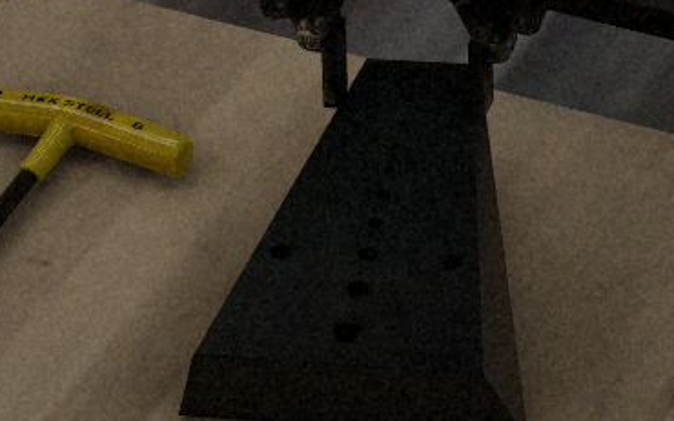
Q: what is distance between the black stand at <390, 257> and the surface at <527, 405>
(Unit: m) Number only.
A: 0.09
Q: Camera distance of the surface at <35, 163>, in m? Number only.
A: 2.15
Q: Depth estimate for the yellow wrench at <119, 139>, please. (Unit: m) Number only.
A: 2.15
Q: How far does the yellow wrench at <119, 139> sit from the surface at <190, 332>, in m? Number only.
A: 0.13
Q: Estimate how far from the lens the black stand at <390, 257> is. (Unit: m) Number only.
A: 2.01
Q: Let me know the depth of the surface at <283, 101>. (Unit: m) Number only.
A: 2.19
